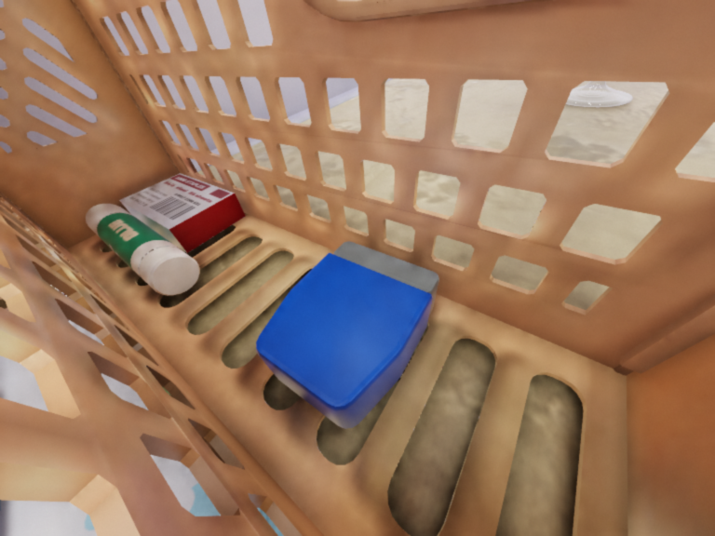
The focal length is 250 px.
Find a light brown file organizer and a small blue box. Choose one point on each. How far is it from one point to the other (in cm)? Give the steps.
Light brown file organizer: at (652, 461), depth ≈ 5.6 cm
Small blue box: at (349, 314), depth ≈ 7.4 cm
Gap across the image ≈ 7.4 cm
Depth gap = 7.4 − 5.6 = 1.8 cm
Total distance = √(gap across the image² + depth gap²) = √(7.4² + 1.8²) = 7.6 cm
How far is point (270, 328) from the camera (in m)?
0.073
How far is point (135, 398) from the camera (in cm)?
6.6
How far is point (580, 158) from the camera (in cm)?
18.2
